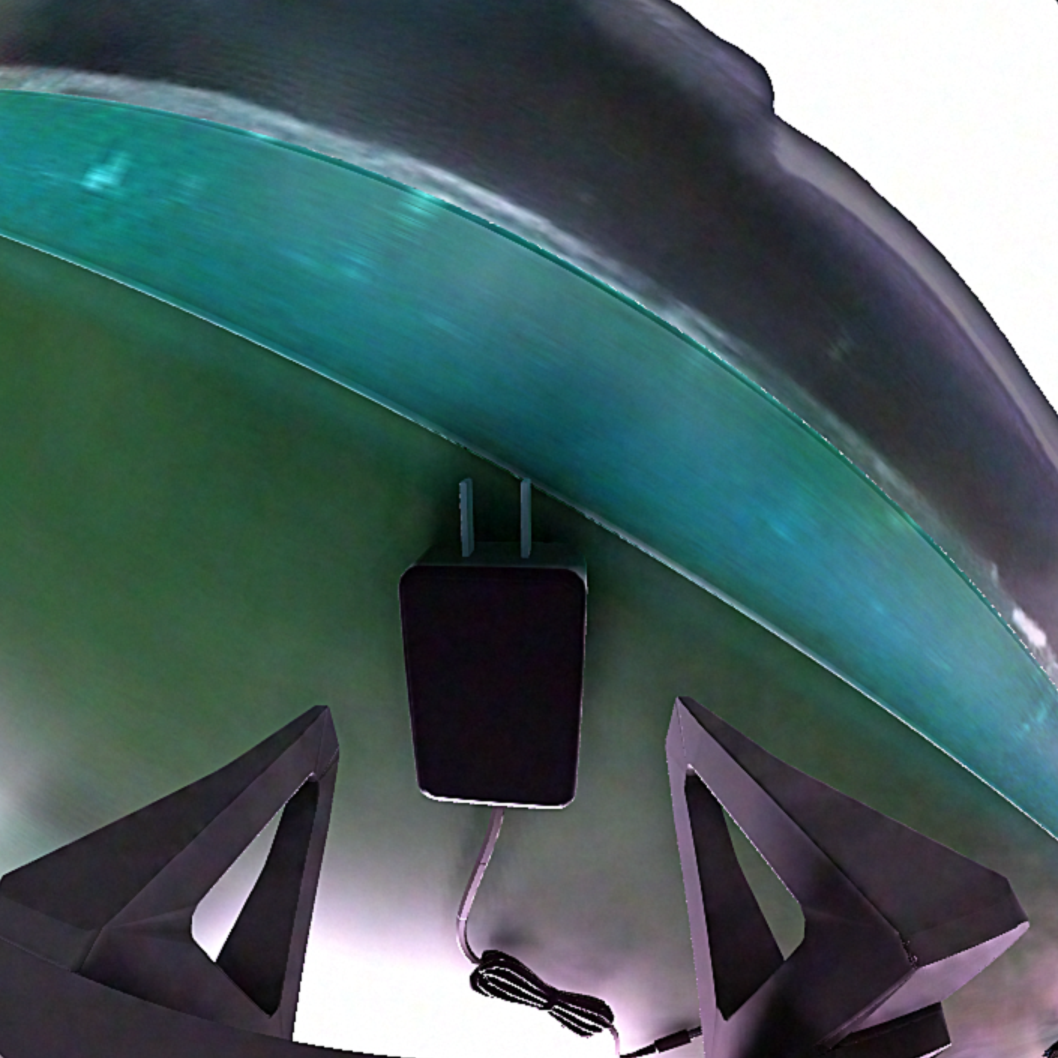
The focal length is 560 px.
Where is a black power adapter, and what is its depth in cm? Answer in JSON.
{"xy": [491, 709], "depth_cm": 12.0}
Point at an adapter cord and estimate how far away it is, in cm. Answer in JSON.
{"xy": [566, 1009], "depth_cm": 17.7}
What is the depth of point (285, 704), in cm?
15.2
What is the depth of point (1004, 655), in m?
0.132
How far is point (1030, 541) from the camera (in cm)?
12.2
